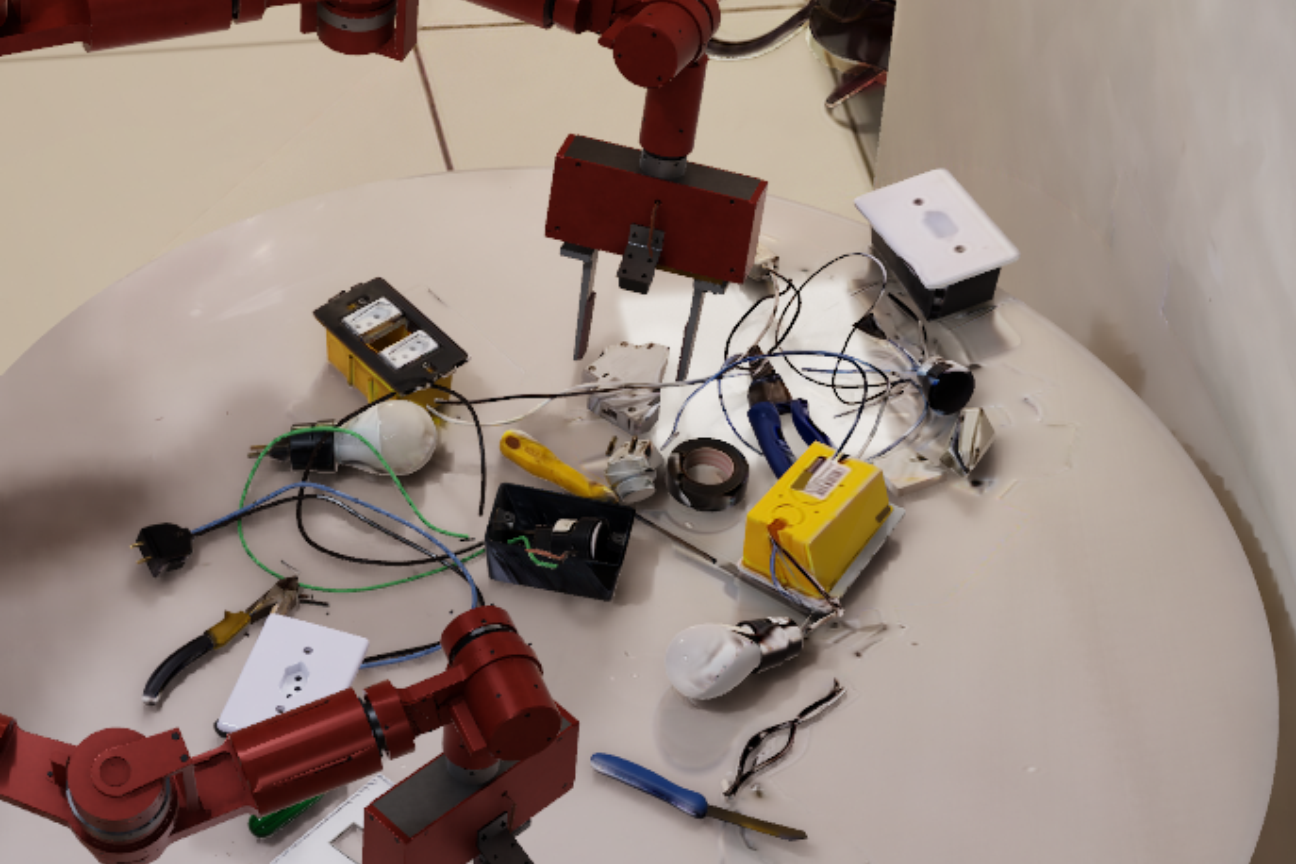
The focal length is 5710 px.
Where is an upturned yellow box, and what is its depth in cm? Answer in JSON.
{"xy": [815, 544], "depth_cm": 435.9}
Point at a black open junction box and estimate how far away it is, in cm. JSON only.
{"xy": [538, 566], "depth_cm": 436.1}
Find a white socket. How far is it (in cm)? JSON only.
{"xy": [925, 242], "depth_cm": 462.0}
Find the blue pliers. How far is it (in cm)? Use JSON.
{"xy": [764, 423], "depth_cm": 450.4}
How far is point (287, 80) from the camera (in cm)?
592.8
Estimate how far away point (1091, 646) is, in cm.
438.9
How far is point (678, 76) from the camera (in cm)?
440.2
